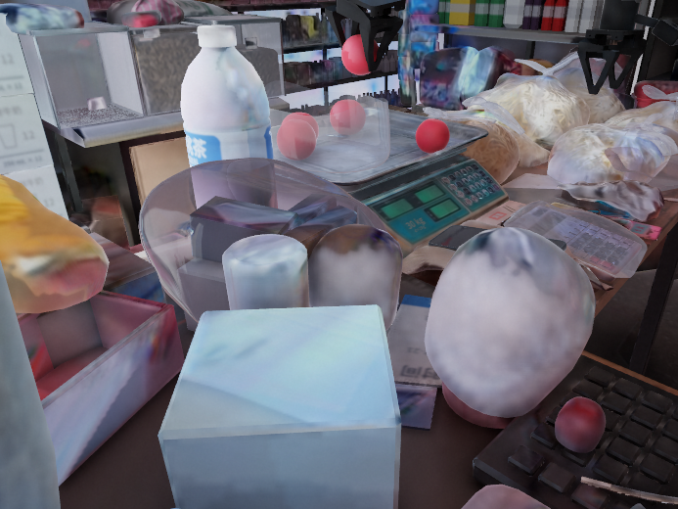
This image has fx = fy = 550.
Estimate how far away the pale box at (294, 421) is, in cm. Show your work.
Real size ~ 11.0 cm
Opposite edges: (160, 427), (400, 418)
Size in pixels = sqrt((400 - 160)**2 + (427 - 418)**2) = 240 px
Depth = focal length * real size / size in pixels = 550 * 11.0 / 240 = 25.2 cm
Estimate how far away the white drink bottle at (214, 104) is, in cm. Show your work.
Real size ~ 8.1 cm
Opposite edges: (181, 108), (267, 100)
Size in pixels = sqrt((267 - 181)**2 + (108 - 100)**2) = 86 px
Depth = focal length * real size / size in pixels = 550 * 8.1 / 86 = 51.8 cm
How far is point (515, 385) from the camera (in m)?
0.31
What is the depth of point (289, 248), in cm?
38.1
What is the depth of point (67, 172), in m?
1.96
